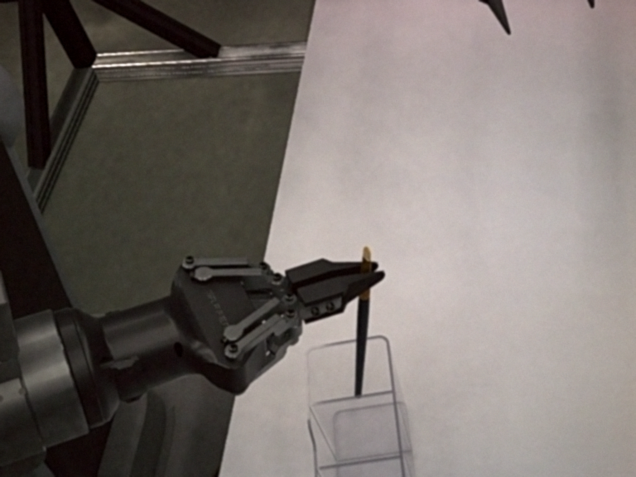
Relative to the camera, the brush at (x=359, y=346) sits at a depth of 2.0 ft.
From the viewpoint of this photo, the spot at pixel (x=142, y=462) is 3.8 ft away.
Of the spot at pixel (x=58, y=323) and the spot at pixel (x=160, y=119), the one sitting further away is the spot at pixel (x=160, y=119).
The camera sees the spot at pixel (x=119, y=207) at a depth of 6.2 ft.
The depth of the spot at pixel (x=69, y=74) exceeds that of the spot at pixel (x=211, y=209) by 1.2 ft.
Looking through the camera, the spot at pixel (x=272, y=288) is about 1.9 ft away.
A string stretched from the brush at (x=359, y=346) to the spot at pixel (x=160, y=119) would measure 5.0 ft.
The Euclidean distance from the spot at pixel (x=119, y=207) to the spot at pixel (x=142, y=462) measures 2.7 ft.
